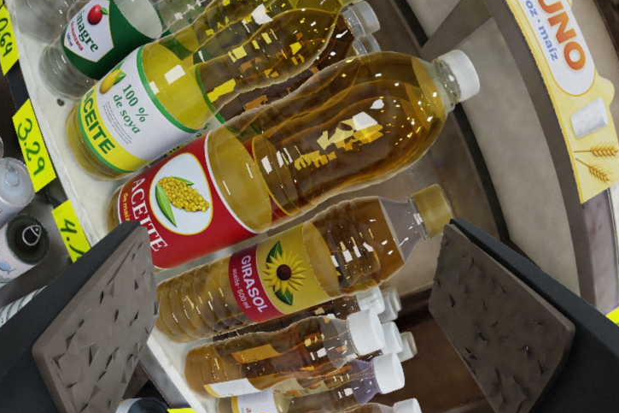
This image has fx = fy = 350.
> how far is the long yellow packaging at <567, 65> off the gripper centerline, left or right? Roughly is fine.
It comes to 15 centimeters right.
> from the fingertips, is the large oil bottle at <257, 176> under 9 centimeters away
(yes/no)
No
> How far must the end effector travel sideways and vertically to aim directly at the medium oil bottle at <142, 115>? Roughly is fine.
Roughly 9 centimeters left and 3 centimeters up.
> Say the move that gets the fingers lined up with the gold cap oil bottle at <272, 275>. Roughly is fine.
0 centimeters left and 7 centimeters down in the tool frame.
